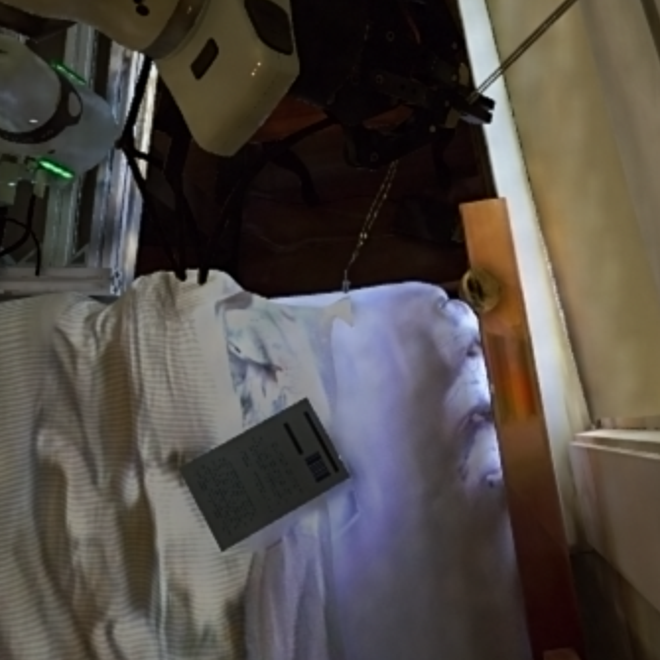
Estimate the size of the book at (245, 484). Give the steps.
Actual size ≈ 19.5 cm
Endpoints: (200, 510), (328, 438)
Size in pixels = √((328 - 200)² + (510 - 438)²) = 147 px
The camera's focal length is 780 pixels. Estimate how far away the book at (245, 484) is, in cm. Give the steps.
Distance = focal length · actual size / size in pixels = 780 · 19.5 / 147 = 103.5 cm
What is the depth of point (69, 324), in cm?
110.2
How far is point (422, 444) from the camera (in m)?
1.102
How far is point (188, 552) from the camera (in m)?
1.035
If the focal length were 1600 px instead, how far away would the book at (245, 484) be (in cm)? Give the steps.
Distance = focal length · actual size / size in pixels = 1600 · 19.5 / 147 = 212.2 cm
